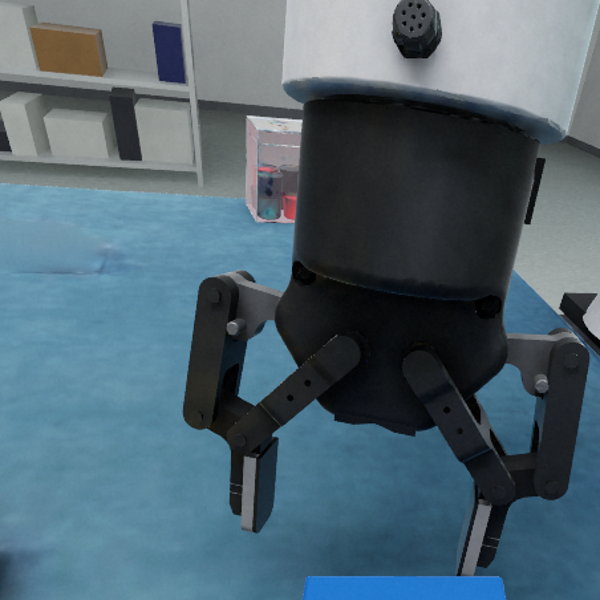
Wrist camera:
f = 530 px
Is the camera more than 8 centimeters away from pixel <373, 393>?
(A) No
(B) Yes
B
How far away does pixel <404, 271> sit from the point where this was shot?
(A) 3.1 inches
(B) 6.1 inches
B
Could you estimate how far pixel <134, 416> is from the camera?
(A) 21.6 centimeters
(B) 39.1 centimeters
B
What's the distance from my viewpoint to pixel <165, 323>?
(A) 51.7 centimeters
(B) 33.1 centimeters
A
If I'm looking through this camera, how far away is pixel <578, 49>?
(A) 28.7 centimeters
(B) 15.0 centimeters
B
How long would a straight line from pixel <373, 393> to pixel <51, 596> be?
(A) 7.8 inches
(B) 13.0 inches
A
